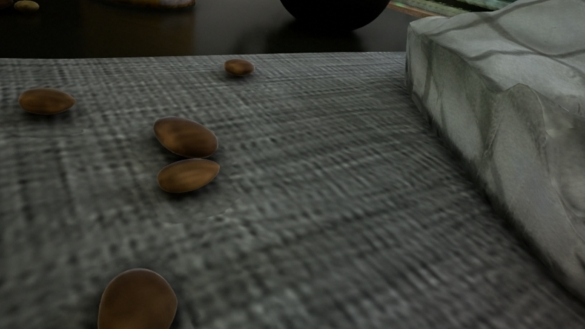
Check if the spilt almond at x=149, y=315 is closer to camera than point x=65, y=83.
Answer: yes
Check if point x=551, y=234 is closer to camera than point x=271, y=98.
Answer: yes
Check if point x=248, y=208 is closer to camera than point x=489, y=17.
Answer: yes
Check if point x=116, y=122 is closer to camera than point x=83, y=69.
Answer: yes
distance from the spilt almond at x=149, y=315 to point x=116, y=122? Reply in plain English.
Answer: The segment joining the spilt almond at x=149, y=315 and point x=116, y=122 has a length of 87 mm.
